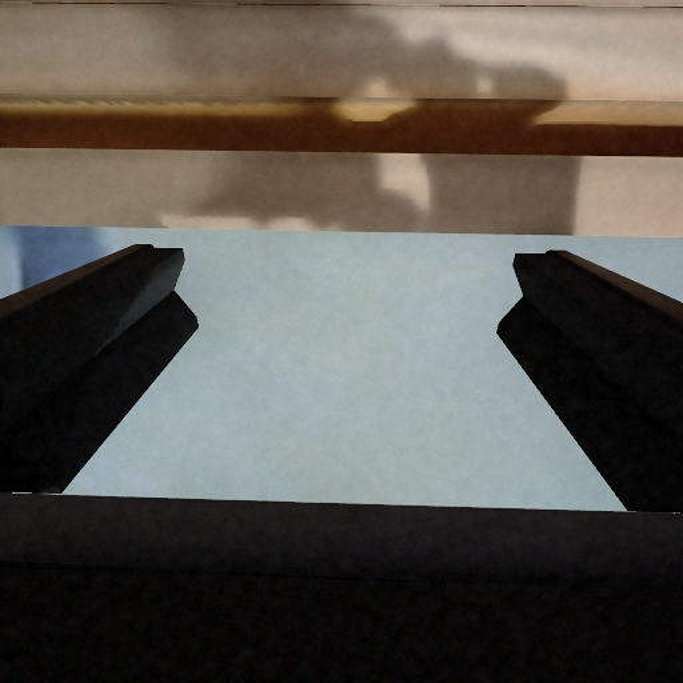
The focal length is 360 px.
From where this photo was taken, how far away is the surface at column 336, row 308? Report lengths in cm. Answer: 15.7 centimetres.
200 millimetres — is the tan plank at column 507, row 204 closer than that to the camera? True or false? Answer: True.
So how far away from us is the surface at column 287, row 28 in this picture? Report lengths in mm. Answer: 83 millimetres.
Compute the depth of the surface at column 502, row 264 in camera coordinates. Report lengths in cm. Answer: 15.3 centimetres.
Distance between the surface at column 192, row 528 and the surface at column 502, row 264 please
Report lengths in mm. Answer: 157 millimetres.
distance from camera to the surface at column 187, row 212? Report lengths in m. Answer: 0.089 metres.
